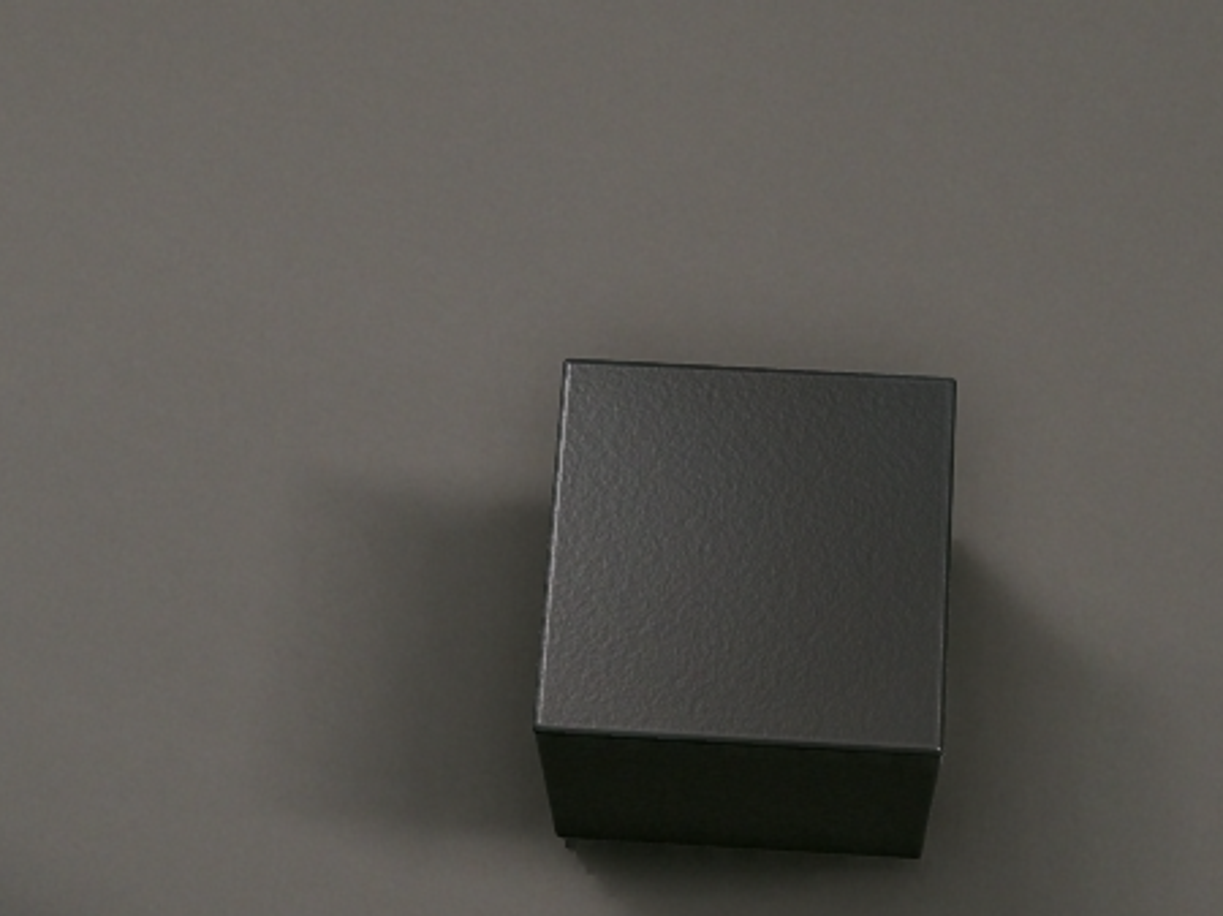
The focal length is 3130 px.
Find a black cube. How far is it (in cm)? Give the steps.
Position in the image: (746, 656)
Endpoints: (543, 598), (948, 618)
Apparent span = √((948 - 543)² + (618 - 598)²) = 405 px
Physical span ≈ 3.5 cm
Depth = focal length × physical span / apparent span = 3130 × 3.5 / 405 = 27.0 cm
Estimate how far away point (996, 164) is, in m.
0.322
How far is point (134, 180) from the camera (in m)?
0.326
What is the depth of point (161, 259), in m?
0.322
